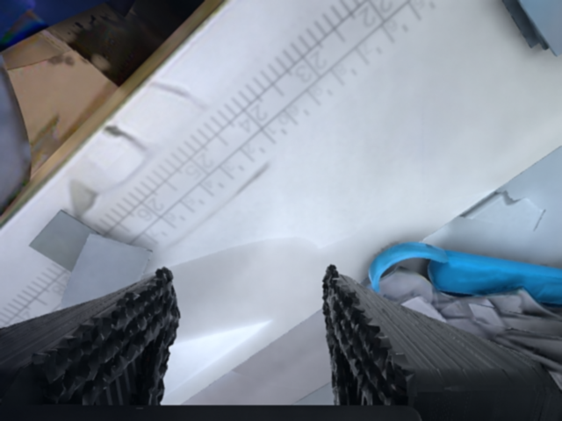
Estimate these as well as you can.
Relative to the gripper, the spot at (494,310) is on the right.
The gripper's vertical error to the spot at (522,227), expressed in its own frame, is 11 mm down.
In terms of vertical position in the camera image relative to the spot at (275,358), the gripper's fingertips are further up.
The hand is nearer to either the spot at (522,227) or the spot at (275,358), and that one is the spot at (275,358).
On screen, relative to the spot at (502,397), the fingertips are higher.
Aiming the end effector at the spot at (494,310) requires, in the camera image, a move down.
